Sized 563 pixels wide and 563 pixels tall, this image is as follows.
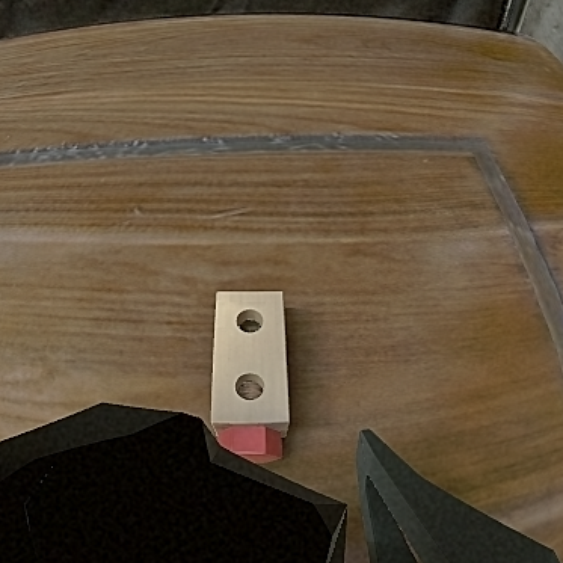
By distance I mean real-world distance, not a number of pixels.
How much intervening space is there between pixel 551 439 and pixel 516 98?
12.94 inches

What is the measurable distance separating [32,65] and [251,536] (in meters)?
0.504

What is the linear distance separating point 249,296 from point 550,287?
186mm

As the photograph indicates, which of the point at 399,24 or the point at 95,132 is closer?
the point at 95,132

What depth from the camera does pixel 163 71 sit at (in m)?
0.353

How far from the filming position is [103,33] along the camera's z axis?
407 mm

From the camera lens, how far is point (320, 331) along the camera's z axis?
215 mm

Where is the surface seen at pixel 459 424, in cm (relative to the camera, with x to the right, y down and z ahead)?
(8.5, 7.2, 18.8)

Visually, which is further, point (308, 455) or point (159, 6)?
point (159, 6)

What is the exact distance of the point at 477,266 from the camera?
0.239 meters

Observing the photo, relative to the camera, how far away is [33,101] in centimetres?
32.5

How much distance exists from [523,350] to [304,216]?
152 millimetres

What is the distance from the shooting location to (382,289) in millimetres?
230

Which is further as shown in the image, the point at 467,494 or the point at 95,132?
the point at 95,132

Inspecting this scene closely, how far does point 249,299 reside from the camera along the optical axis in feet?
0.621

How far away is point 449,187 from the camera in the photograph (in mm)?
276

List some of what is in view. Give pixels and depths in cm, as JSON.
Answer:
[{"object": "wooden block", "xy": [257, 350], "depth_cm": 17.6}]

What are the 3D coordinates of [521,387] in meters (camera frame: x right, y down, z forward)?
(0.125, 0.060, 0.197)
